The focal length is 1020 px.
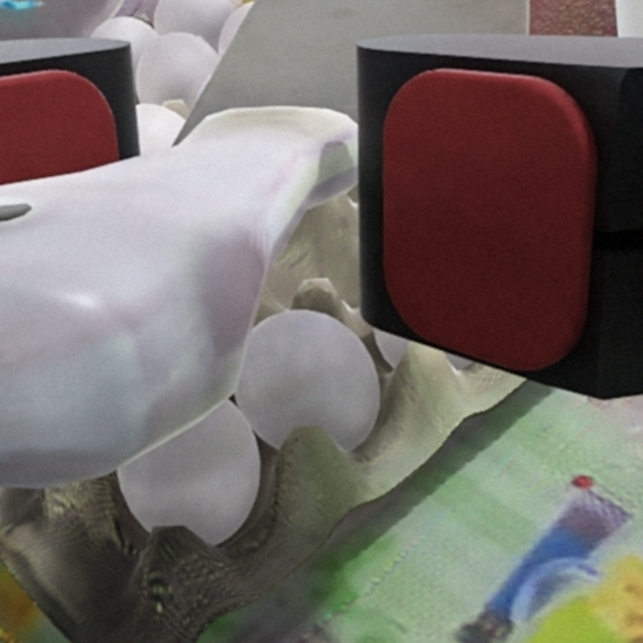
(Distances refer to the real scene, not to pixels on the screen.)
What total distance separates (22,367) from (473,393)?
27.0 centimetres

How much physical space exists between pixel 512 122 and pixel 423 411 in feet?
0.658

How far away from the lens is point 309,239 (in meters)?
0.392

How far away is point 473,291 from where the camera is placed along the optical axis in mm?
124

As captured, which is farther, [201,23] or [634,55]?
[201,23]

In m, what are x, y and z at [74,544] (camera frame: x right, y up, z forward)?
(-0.070, -0.063, 0.288)

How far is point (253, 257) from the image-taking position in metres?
0.087

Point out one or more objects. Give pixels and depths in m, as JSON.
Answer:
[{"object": "white handled spatula", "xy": [74, 365], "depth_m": 0.063}]

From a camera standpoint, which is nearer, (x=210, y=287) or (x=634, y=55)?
(x=210, y=287)

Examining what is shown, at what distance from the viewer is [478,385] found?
32.6cm

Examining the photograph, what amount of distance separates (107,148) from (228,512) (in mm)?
161

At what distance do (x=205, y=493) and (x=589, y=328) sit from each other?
0.173m

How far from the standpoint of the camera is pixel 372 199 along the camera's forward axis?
13.6 centimetres

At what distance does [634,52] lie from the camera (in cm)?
11.8

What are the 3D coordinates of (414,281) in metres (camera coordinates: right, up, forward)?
(0.012, 0.005, 0.131)

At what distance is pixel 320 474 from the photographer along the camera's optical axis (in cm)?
28.2

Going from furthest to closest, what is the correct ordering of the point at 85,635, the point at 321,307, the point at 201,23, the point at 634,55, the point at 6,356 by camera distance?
the point at 201,23 > the point at 321,307 > the point at 85,635 > the point at 634,55 > the point at 6,356

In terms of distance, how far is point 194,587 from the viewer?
25.9 centimetres
